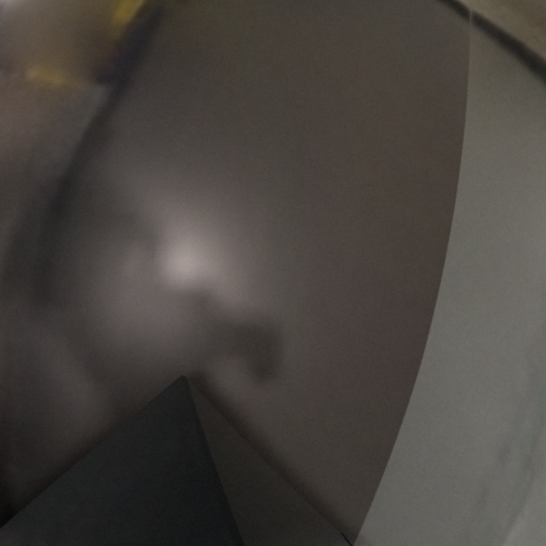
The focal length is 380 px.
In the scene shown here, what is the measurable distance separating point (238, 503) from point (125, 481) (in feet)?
0.271

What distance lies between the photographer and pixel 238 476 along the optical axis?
0.538 ft

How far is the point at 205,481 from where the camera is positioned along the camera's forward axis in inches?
5.23

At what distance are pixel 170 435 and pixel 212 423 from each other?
35 mm

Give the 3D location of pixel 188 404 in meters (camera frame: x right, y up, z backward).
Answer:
(-0.050, -0.077, -0.213)

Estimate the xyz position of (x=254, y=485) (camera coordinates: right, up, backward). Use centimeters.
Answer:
(-1.0, -11.1, -17.8)

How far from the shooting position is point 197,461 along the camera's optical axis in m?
0.150

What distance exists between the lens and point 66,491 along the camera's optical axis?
8.17 inches

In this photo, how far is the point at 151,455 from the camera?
18.2cm

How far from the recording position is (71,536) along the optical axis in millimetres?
148

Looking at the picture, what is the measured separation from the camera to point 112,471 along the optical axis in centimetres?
19.3

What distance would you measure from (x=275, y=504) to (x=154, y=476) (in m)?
0.070

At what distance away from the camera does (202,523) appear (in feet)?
0.361

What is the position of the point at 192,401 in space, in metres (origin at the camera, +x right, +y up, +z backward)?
(-0.049, -0.077, -0.219)

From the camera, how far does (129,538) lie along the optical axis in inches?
4.85
